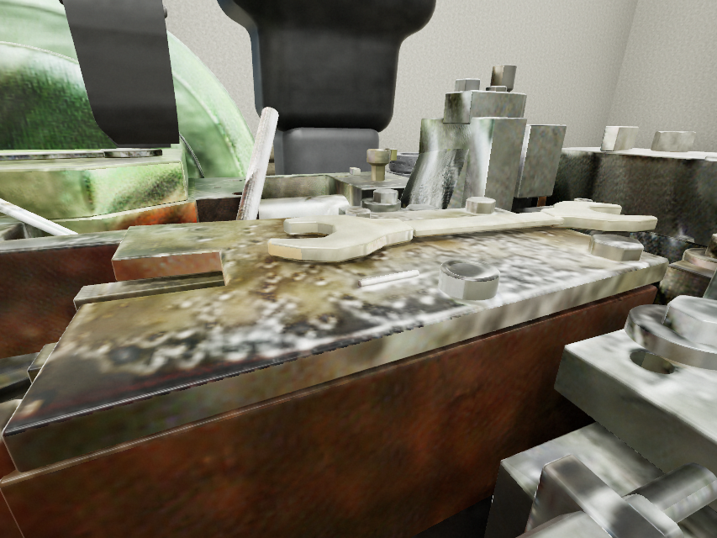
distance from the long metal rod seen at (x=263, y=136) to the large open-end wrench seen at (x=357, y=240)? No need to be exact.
Approximately 24 centimetres.
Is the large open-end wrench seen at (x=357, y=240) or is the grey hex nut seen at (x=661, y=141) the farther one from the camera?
The grey hex nut.
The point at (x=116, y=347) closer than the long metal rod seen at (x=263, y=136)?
Yes.
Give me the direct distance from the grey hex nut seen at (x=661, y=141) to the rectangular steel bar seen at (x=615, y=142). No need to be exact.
Approximately 5 centimetres.
